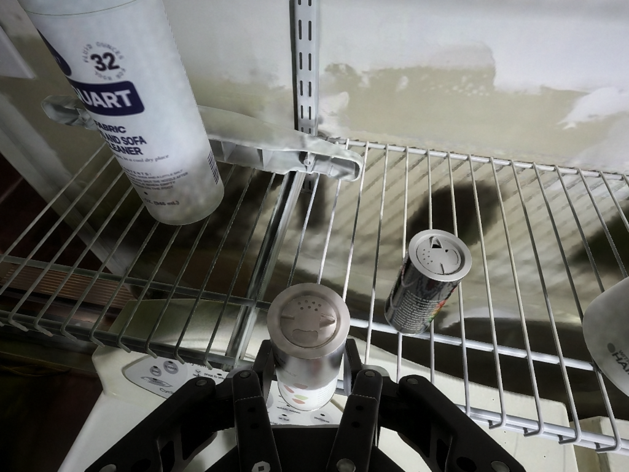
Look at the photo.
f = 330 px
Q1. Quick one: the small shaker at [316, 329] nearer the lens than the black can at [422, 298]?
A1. yes

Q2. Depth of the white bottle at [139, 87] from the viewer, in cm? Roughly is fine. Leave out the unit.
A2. 23

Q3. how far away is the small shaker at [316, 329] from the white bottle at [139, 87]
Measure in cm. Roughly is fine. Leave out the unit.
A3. 20

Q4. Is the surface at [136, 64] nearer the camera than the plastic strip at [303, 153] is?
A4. yes

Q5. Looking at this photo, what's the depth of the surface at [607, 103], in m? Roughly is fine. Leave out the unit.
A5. 0.37

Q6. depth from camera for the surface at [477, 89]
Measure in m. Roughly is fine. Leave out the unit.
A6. 0.38

